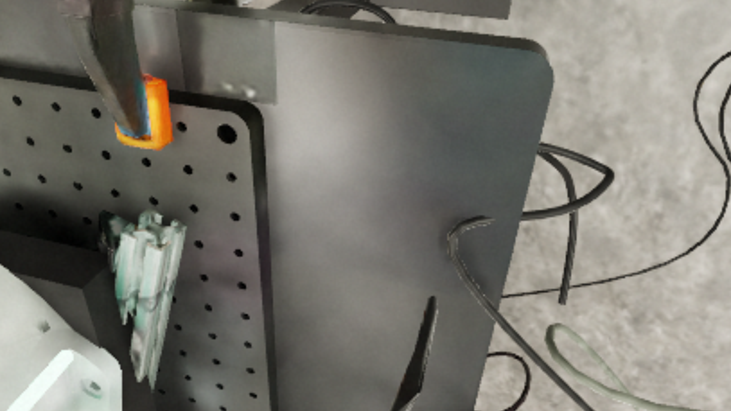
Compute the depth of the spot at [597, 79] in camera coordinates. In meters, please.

~0.991 meters

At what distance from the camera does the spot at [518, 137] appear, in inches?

~8.7 inches

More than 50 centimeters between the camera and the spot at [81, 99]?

no

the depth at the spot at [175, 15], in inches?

~9.1 inches

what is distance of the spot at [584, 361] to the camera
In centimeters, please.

~143.1 centimeters

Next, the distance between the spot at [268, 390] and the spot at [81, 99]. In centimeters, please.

~22.2 centimeters

